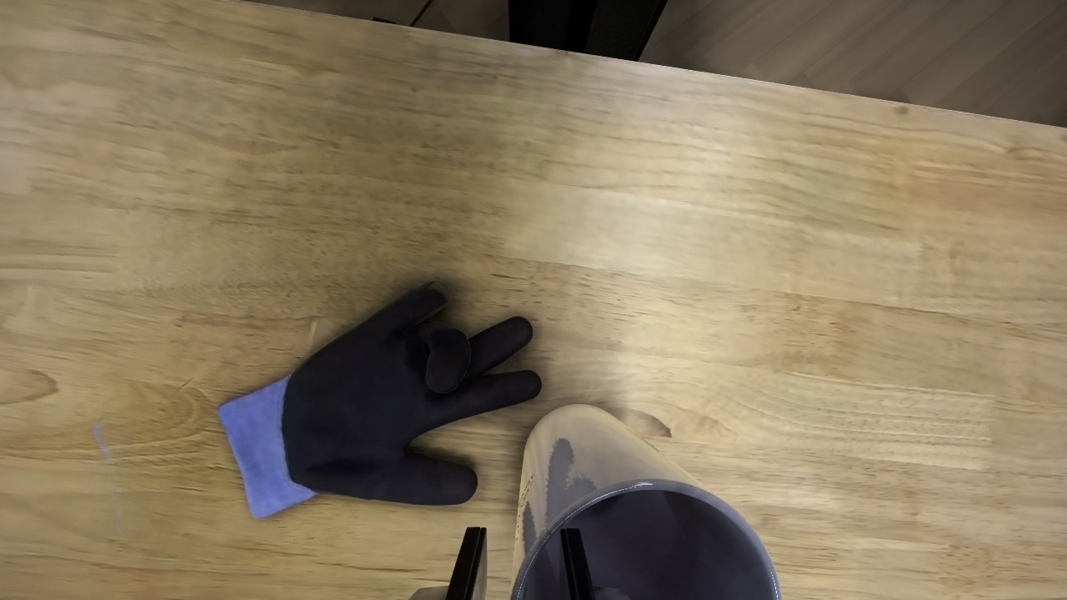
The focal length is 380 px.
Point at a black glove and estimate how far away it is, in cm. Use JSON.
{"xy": [363, 386], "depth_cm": 22.3}
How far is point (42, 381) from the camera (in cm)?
22.7
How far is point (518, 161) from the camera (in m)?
0.24
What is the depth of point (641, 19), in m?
0.54
